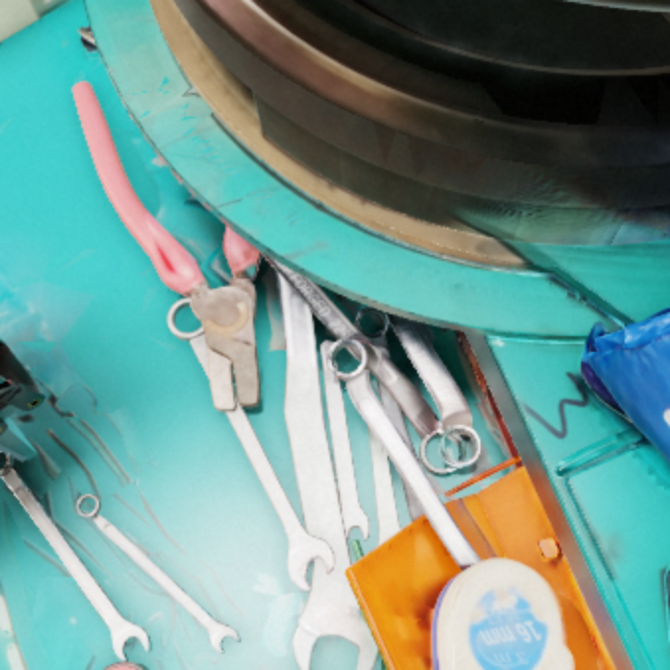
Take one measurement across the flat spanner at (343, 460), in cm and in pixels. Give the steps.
Actual size ≈ 10.3 cm
Edge pixels: (321, 344), (357, 527)
Size in pixels = √((357 − 321)² + (527 − 344)²) = 187 px
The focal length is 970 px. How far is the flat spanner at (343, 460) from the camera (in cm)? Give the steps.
Distance from the camera = focal length × actual size / size in pixels = 970 × 10.3 / 187 = 53.4 cm
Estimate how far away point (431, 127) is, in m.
0.348
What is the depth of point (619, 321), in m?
0.415
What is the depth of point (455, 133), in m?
0.347
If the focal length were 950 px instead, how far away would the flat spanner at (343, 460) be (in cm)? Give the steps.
Distance from the camera = focal length × actual size / size in pixels = 950 × 10.3 / 187 = 52.3 cm
